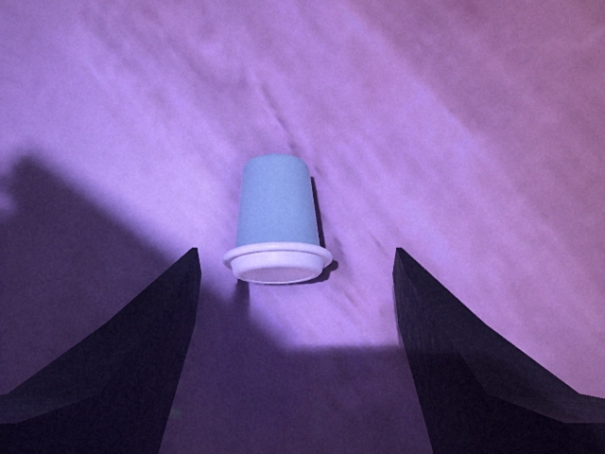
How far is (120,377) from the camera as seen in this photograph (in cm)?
9.2

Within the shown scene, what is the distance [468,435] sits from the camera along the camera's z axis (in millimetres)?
94

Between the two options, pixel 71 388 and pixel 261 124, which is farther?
pixel 261 124

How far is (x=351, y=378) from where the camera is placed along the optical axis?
0.184 metres

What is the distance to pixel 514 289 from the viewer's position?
0.195 meters

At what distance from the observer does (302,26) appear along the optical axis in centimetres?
20.0

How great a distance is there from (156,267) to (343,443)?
0.097 metres

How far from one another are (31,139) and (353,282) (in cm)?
13.6

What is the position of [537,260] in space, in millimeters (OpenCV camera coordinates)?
(97, 14, 198)

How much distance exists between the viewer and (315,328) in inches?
7.30

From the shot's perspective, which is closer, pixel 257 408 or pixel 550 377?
pixel 550 377

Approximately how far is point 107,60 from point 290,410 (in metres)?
0.155

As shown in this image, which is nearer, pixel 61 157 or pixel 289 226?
pixel 289 226

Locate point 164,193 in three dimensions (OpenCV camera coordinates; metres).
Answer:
(-0.054, -0.013, 0.186)

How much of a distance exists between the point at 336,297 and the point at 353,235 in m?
0.026

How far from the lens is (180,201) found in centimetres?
18.6

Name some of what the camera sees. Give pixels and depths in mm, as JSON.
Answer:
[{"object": "small container", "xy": [284, 199], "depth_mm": 161}]

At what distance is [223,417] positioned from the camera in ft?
0.584
